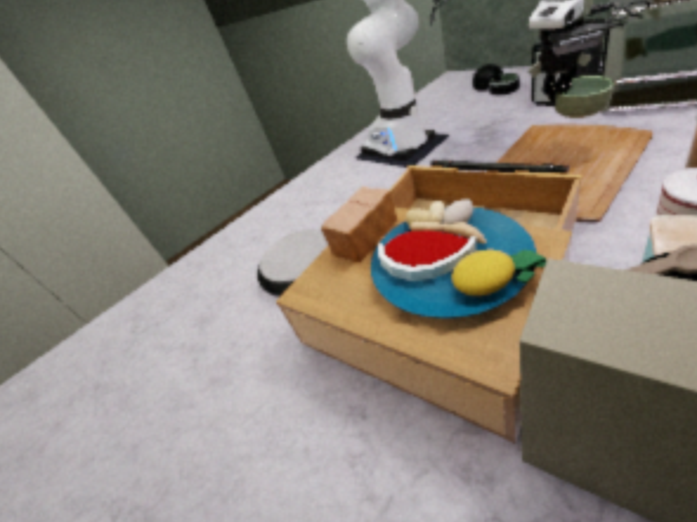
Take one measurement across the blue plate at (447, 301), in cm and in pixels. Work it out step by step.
Physical span ≈ 20.8 cm
Opposite edges: (371, 277), (507, 300)
Apparent span = √((507 - 371)² + (300 - 277)²) = 138 px
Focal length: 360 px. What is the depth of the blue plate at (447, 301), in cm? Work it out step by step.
Depth = focal length × physical span / apparent span = 360 × 20.8 / 138 = 54.3 cm
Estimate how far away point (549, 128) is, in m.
1.063
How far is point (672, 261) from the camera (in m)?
0.413
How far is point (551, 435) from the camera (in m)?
0.389
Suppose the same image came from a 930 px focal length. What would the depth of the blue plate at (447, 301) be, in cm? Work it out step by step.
Depth = focal length × physical span / apparent span = 930 × 20.8 / 138 = 140.2 cm
